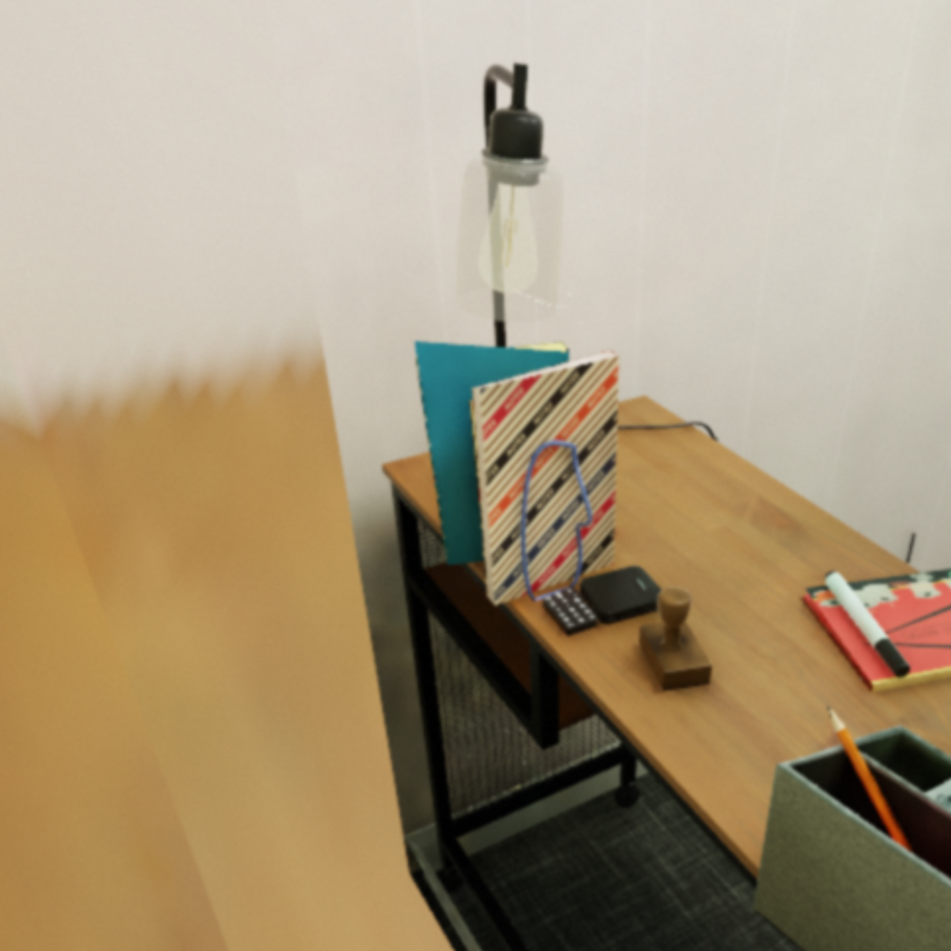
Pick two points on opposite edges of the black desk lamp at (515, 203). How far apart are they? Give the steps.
True size ≈ 9.0 cm
Edge pixels: (459, 205), (564, 203)
Size in the image = sqrt((564 - 459)^2 + (205 - 203)^2) = 105 px
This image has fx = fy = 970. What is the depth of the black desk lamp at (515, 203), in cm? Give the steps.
Distance = focal length * true size / size in the image = 970 * 9.0 / 105 = 83.1 cm
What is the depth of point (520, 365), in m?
0.839
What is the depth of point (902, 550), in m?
1.842
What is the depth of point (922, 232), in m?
1.423
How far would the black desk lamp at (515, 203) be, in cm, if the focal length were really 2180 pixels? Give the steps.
Distance = focal length * true size / size in the image = 2180 * 9.0 / 105 = 186.9 cm
